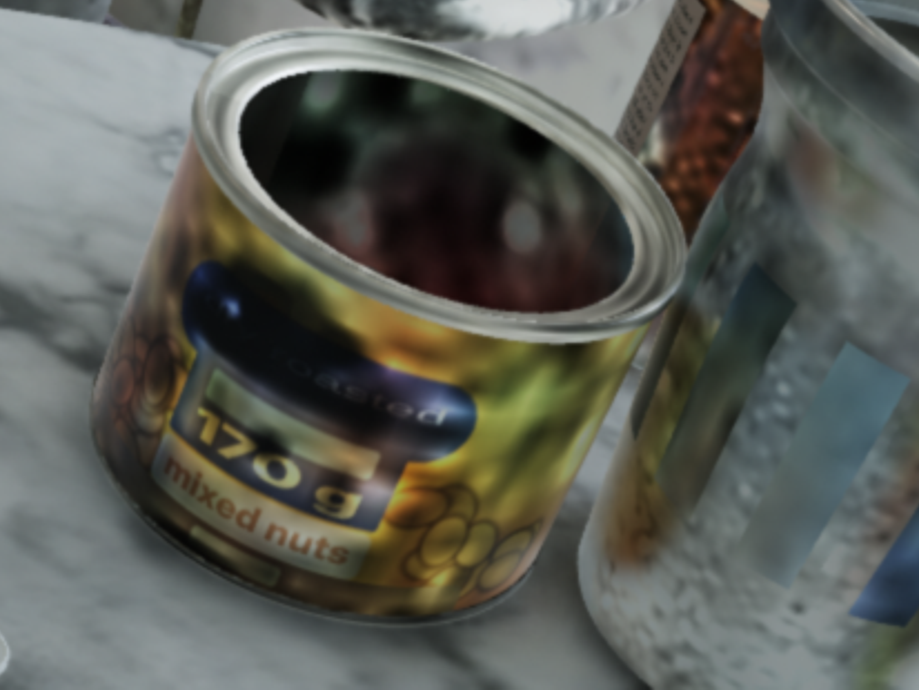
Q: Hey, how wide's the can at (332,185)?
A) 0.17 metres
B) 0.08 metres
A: B)
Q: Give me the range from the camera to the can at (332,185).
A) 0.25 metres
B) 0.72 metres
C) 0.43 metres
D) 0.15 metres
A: C)
